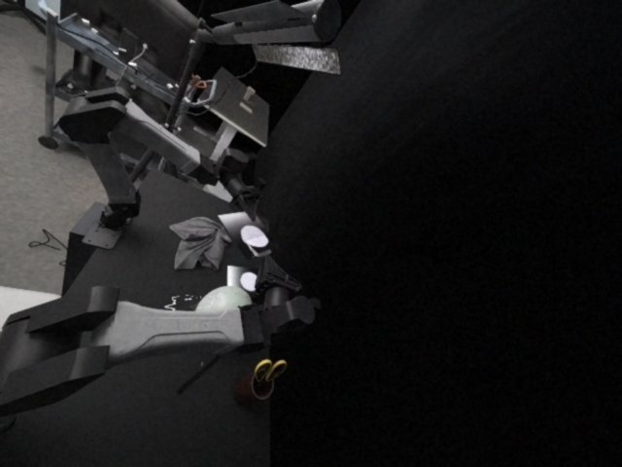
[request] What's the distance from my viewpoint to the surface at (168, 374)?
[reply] 22.8 inches
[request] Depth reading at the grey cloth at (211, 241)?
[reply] 35.3 inches
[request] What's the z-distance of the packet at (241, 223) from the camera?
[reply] 23.6 inches
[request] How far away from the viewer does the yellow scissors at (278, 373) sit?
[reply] 25.2 inches
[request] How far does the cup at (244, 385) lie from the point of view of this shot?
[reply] 24.4 inches
